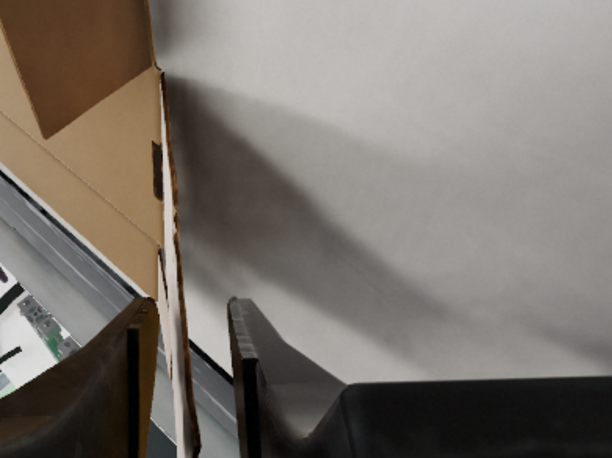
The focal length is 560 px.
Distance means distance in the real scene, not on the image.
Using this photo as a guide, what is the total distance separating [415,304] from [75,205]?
0.586 ft

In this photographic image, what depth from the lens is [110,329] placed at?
0.370 feet

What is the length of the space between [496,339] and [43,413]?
0.104 meters

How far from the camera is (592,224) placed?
0.102m

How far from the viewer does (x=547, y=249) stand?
0.112 metres

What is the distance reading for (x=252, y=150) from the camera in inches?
6.01

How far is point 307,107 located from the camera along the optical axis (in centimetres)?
12.6

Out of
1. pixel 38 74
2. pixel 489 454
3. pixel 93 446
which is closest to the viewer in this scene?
pixel 489 454

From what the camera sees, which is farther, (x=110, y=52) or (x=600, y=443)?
(x=110, y=52)

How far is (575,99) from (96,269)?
1.137 ft

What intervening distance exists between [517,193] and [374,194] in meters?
0.033

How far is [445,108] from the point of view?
10.4cm

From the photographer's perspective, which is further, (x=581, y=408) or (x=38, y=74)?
(x=38, y=74)

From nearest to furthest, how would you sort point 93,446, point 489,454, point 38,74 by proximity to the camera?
point 489,454 → point 93,446 → point 38,74

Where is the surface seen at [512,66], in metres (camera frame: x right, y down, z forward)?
(0.031, -0.025, 0.091)

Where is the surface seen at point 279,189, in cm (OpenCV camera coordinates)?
(-0.8, -1.1, 15.7)

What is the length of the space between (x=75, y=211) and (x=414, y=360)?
17.7 cm

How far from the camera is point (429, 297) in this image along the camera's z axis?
14.6 cm

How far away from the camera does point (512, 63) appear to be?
9.0 centimetres

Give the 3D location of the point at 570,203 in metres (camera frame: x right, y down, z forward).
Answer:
(0.043, -0.005, 0.102)

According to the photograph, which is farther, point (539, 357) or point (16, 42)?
point (539, 357)

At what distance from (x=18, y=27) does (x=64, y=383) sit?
72mm

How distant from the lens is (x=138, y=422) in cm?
11.7
